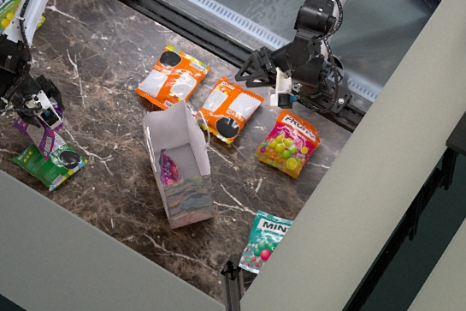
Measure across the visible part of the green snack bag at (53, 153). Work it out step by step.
True size: about 11.1 cm
Edges: (34, 175), (64, 142)
Size in pixels = sqrt((64 - 34)^2 + (175 - 142)^2) = 45 px
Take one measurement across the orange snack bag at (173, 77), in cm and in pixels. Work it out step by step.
True size: about 15.7 cm
Edges: (155, 104), (189, 55)
Size in pixels = sqrt((189 - 155)^2 + (104 - 55)^2) = 60 px
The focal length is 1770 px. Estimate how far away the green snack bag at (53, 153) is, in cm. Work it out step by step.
Depth = focal length * true size / size in pixels = 1770 * 11.1 / 45 = 436.6 cm
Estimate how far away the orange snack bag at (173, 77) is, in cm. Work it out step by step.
Depth = focal length * true size / size in pixels = 1770 * 15.7 / 60 = 463.1 cm
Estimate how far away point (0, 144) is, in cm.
438.5
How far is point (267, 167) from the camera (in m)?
4.345
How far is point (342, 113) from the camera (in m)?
4.402
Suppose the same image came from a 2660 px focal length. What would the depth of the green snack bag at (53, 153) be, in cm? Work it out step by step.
Depth = focal length * true size / size in pixels = 2660 * 11.1 / 45 = 656.1 cm
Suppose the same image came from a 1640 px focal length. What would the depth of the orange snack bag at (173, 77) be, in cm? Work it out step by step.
Depth = focal length * true size / size in pixels = 1640 * 15.7 / 60 = 429.1 cm
